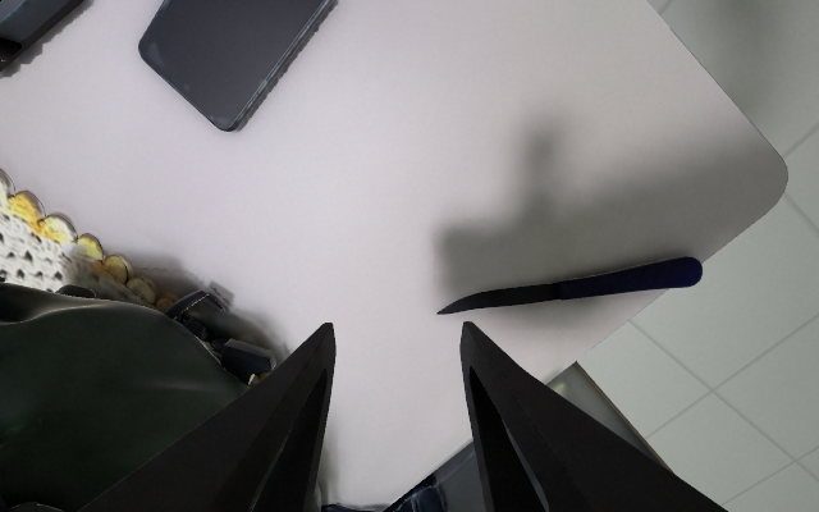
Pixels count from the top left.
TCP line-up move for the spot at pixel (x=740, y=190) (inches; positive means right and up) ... (10, 0)
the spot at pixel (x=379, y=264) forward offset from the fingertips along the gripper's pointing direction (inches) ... 6
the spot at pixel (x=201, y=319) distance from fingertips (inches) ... 10
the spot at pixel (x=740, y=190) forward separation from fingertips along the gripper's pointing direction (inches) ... 6
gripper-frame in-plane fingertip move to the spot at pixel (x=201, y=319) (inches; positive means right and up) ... (-7, -4)
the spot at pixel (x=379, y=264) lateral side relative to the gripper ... left
